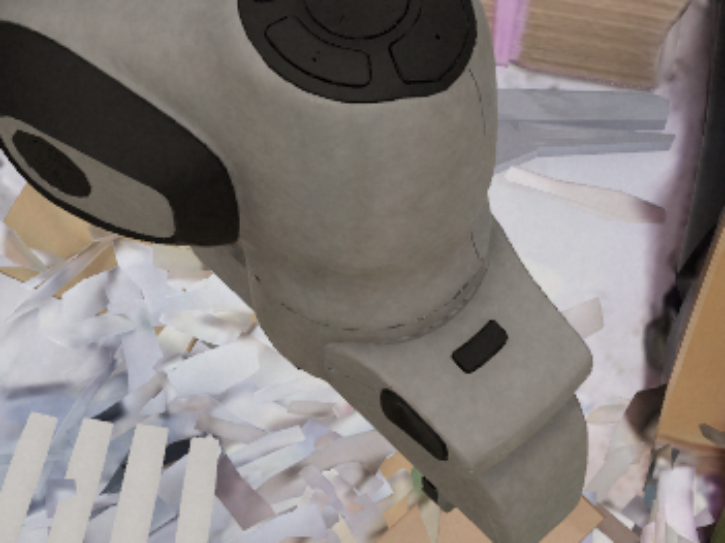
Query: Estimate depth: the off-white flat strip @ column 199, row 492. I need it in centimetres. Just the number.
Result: 91.7
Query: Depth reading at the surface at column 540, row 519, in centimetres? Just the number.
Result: 69.8
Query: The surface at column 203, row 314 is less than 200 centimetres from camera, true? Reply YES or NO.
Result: YES
